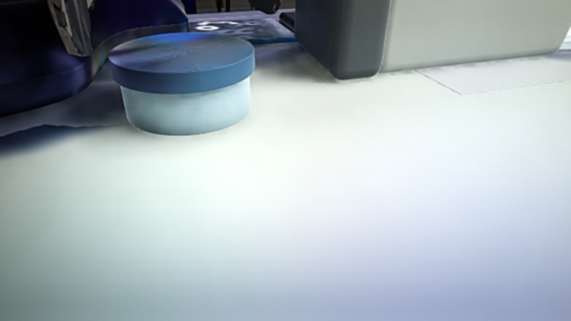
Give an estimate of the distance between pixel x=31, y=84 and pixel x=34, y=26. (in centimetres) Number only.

3.8

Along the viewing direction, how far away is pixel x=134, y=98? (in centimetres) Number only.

20.2

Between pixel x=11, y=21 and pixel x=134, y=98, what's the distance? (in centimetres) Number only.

9.3

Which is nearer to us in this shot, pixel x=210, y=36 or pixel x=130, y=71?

pixel x=130, y=71

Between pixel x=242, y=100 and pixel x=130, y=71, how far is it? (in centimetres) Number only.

5.7

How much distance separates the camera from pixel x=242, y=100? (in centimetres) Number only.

21.8

